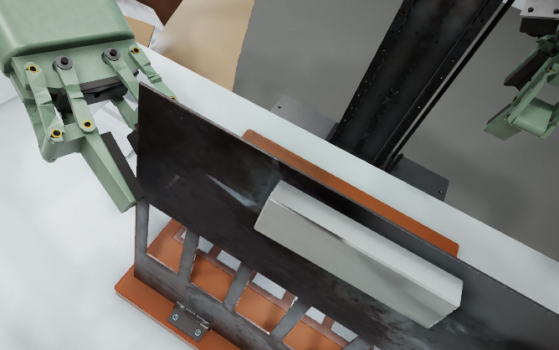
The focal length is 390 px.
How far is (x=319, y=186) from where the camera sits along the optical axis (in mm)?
197

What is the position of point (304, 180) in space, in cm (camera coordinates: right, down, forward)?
(1.2, 0.2, 19.9)

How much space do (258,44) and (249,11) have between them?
103.6 cm

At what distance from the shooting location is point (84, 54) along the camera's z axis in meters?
0.256

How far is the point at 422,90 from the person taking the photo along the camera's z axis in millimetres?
845

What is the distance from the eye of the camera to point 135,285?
0.382m

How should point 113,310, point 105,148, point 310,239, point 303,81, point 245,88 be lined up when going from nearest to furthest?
1. point 310,239
2. point 105,148
3. point 113,310
4. point 245,88
5. point 303,81

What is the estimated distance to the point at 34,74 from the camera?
22.6 cm

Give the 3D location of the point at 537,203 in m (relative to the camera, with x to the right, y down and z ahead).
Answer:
(1.051, 0.111, 1.725)

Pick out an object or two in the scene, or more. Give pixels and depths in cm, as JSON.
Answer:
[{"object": "rectangular board", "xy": [499, 336], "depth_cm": 20.9}]

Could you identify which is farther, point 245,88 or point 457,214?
point 245,88

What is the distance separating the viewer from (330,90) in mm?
1847

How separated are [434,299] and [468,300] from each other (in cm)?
2.4

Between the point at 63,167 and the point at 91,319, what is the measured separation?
191 millimetres

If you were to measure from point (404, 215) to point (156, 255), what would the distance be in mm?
313

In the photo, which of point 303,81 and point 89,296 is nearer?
point 89,296

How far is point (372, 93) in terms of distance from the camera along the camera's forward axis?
2.956 ft

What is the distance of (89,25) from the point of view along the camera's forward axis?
25.6 centimetres
